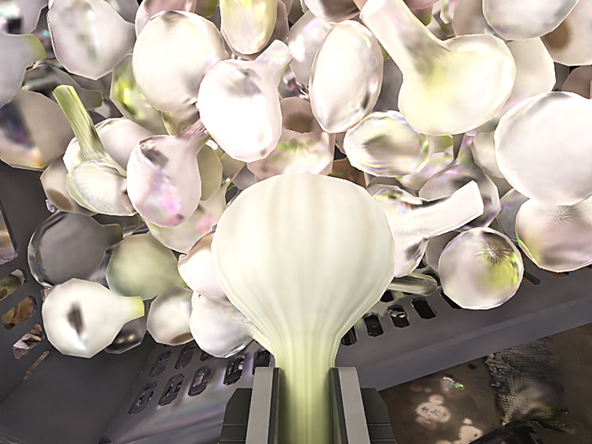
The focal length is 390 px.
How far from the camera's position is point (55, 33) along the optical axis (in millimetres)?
205

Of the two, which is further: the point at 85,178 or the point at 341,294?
the point at 85,178

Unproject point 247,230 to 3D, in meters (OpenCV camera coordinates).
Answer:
(-0.013, 0.002, 0.106)

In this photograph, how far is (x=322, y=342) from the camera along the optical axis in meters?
0.109

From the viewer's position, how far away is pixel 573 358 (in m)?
0.510

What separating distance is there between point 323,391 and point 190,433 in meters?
0.118

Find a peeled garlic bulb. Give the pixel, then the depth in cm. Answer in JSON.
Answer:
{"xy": [304, 297], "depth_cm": 10.4}

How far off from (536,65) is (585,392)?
0.530 m

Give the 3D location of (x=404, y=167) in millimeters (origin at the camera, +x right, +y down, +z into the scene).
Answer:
(54, -27, 194)

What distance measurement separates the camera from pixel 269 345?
210mm

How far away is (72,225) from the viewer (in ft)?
0.707

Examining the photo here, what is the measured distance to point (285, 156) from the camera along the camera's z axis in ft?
0.667

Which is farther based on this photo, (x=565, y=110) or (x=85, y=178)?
(x=85, y=178)

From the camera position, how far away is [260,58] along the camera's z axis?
0.187 metres

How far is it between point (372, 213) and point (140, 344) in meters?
0.240

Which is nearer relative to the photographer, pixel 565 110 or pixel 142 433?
pixel 565 110

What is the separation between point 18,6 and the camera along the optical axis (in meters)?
0.216

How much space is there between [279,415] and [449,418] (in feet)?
1.732
